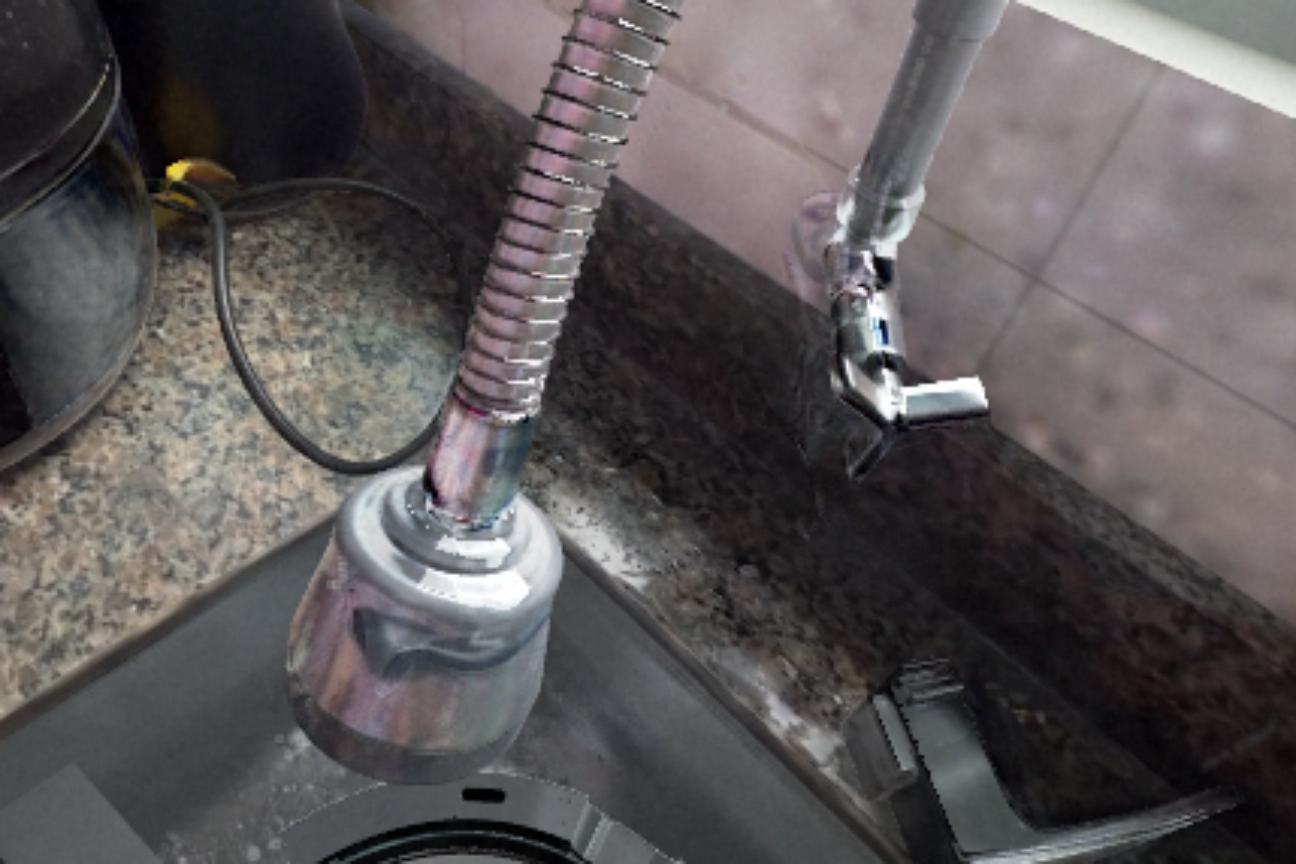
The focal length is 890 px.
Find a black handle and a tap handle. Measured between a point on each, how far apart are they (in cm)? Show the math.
Black handle: at (950, 783), depth ≈ 31.9 cm
Tap handle: at (947, 409), depth ≈ 28.1 cm
Difference across the image ≈ 13.6 cm
Depth difference = 31.9 - 28.1 = 3.8 cm
Total distance = √(difference across the image² + depth difference²) = √(13.6² + 3.8²) = 14.1 cm
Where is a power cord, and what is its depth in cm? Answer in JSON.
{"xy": [188, 176], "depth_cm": 49.4}
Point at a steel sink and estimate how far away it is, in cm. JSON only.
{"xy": [131, 644], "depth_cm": 37.7}
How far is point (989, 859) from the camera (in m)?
0.311
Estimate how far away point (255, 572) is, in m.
0.410
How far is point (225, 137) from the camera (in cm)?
50.2
